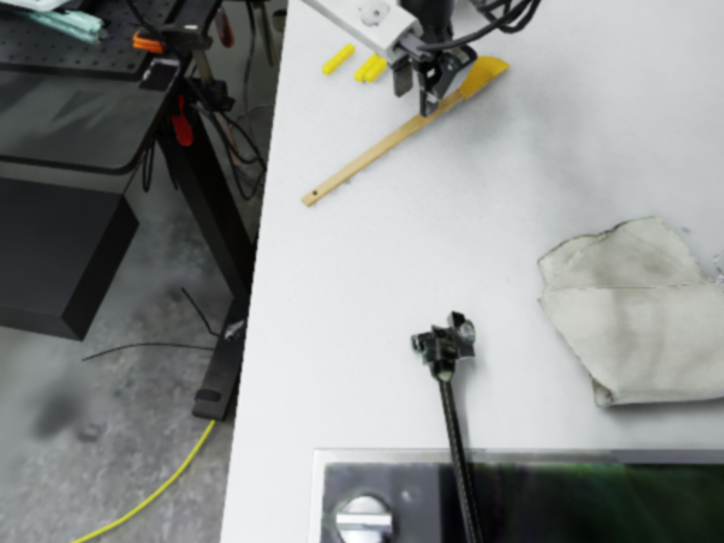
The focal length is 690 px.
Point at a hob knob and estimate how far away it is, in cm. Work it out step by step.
Position in the image: (374, 526)
Opposite edges: (336, 525), (394, 525)
Size in the image = 394 - 336 = 58 px
Physical size: about 4.2 cm
Depth = focal length * physical size / size in the image = 690 * 4.2 / 58 = 50.0 cm
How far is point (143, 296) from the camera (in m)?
1.732
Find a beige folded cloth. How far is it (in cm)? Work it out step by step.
Position in the image: (622, 283)
Opposite edges: (598, 233), (690, 399)
Size in the image = sqrt((690 - 598)^2 + (399 - 233)^2) = 190 px
Physical size: about 17.0 cm
Depth = focal length * physical size / size in the image = 690 * 17.0 / 190 = 61.7 cm
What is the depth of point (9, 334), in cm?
171.0
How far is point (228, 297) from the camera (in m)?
1.704
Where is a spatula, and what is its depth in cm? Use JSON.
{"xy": [474, 81], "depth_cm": 77.2}
